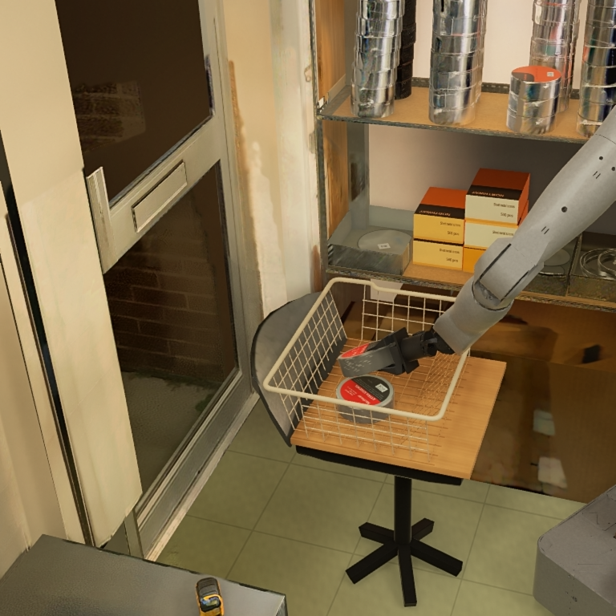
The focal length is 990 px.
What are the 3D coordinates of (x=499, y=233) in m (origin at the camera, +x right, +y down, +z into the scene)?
(0.574, -0.223, 2.984)

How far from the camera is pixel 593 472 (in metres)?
3.056

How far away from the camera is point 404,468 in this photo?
2462mm

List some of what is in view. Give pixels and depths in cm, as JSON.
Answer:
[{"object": "glass door", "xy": [156, 506], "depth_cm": 302.6}, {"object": "short foil tape roll", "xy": [546, 110], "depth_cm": 266.0}, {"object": "grey rectangular container", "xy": [344, 237], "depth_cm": 329.4}]

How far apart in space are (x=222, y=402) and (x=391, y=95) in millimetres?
1213

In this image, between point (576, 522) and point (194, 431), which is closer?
point (576, 522)

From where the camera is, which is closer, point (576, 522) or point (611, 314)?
point (576, 522)

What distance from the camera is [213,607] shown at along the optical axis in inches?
79.15

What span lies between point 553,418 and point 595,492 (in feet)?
0.972

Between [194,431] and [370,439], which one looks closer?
[370,439]

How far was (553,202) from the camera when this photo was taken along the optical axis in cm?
184.2

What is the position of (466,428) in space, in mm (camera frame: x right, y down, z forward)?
(399, 304, 2506)

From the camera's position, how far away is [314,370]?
2.690 metres

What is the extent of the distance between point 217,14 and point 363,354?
3.844 ft

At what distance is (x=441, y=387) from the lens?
265.5 centimetres

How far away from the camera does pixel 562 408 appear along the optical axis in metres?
2.976

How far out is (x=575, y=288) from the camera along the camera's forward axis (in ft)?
9.584

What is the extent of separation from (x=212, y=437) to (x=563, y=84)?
1597 millimetres
